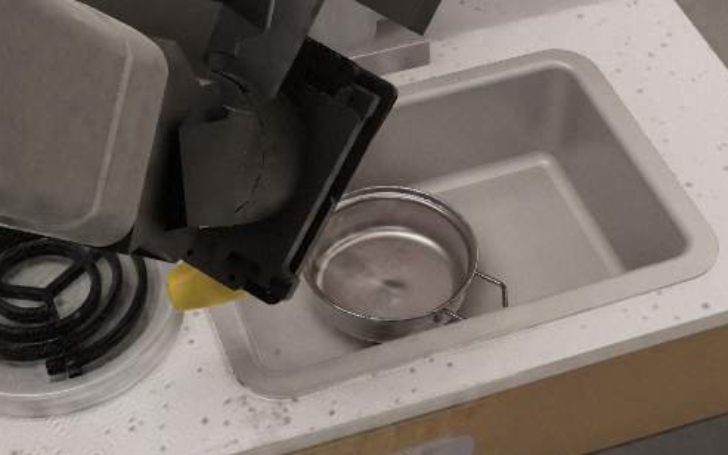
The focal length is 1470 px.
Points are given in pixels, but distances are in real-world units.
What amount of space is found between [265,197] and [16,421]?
222 mm

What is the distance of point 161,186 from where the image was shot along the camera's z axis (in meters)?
0.402

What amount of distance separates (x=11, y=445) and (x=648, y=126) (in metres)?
0.387

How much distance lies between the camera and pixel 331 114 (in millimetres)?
561

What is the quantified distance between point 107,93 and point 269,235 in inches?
8.64

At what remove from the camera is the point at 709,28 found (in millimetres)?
1830

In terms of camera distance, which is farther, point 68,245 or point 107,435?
point 68,245

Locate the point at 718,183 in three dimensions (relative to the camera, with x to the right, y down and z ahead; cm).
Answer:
(19.1, -2.3, 79.0)

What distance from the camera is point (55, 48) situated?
1.075 feet

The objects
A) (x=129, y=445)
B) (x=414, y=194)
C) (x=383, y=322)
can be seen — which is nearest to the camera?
(x=129, y=445)

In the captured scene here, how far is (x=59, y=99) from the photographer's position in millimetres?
334

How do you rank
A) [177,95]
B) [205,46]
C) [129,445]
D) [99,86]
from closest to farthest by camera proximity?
[99,86] → [177,95] → [205,46] → [129,445]

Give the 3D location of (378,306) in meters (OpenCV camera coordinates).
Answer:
(0.008, 0.044, 0.814)

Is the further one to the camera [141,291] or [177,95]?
[141,291]

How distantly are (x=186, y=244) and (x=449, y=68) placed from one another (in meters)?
0.445

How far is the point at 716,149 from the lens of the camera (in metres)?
0.807

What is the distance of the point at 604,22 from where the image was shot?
2.886 ft

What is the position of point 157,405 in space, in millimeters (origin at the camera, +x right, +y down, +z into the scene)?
(-97, 84, 688)

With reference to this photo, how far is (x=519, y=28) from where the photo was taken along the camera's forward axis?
875 mm

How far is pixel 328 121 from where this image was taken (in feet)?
1.842

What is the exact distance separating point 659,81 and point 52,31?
57.3 cm

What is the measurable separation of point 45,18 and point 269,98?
22.0 centimetres

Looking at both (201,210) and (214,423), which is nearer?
(201,210)
